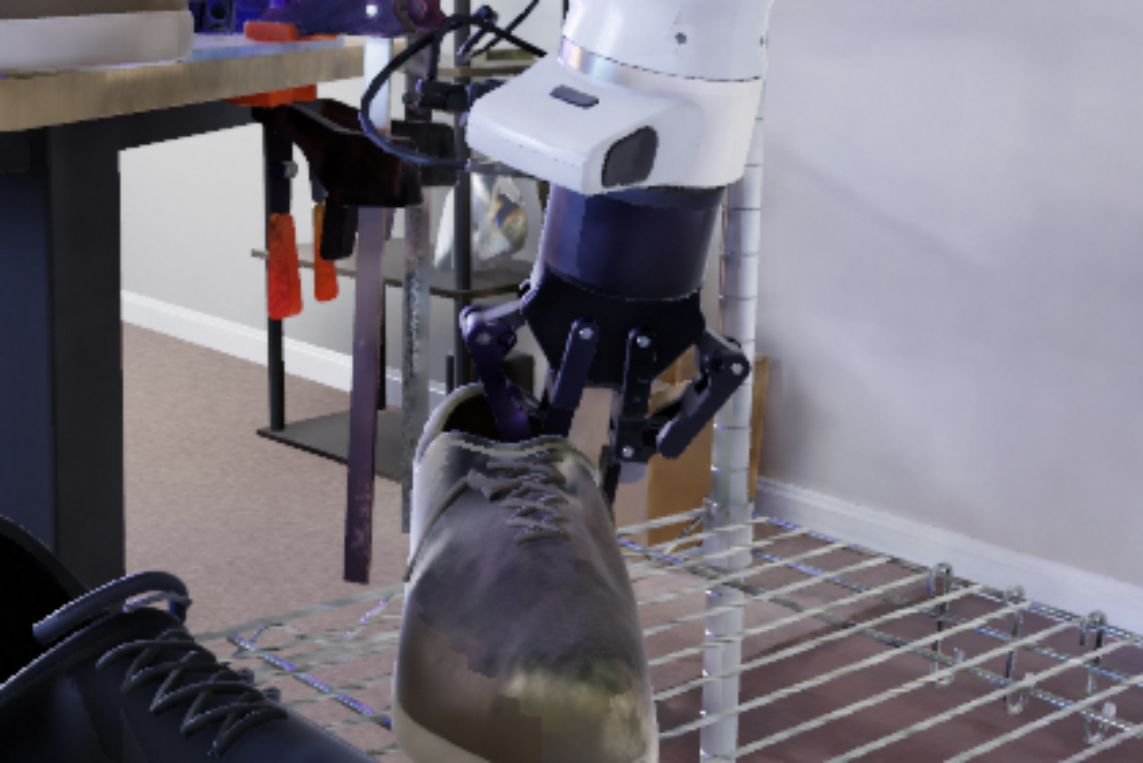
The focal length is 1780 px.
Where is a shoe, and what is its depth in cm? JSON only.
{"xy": [567, 646], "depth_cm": 65.3}
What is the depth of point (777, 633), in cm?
245.3
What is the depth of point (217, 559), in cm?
269.0
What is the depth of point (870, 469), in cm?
278.6
